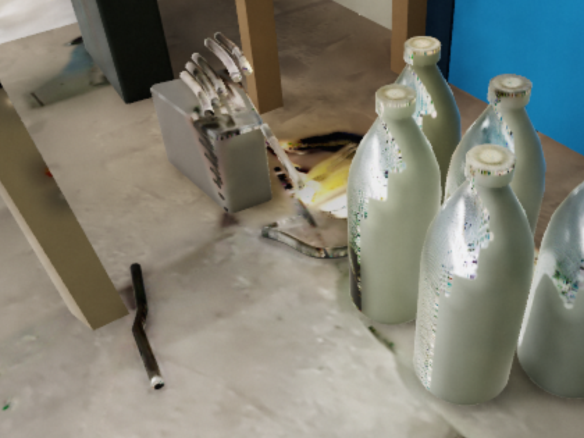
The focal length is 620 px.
Q: Given the point at <173, 104> and the bottle at pixel <476, 250>, return the one farther from the camera.
A: The point at <173, 104>, I'd say.
Q: Given the grey block at pixel <199, 143> and the black bent rod at pixel <152, 371>, return the one farther from the camera.
A: The grey block, I'd say.
Q: Given the point at <424, 171> and the point at <130, 22>, return the one farther from the camera.
A: The point at <130, 22>, I'd say.
Q: Given the point at <270, 231> and the point at <526, 127>, return the one farther from the camera.
A: The point at <270, 231>, I'd say.
Q: Given the point at <337, 255> and the point at <477, 351>, return the one farther from the camera.
A: The point at <337, 255>, I'd say.
Q: What distance is there between the bottle at pixel <476, 250> and the black bent rod at pixel <152, 371>, in cm?
A: Looks like 33.9 centimetres.
Q: The point at <337, 255> is how far from the grey block at pixel <199, 143>, in cm?
A: It comes to 22.6 centimetres.
Q: The point at <130, 22> from the point at <173, 104>, distance, in cm?
A: 26.4 centimetres
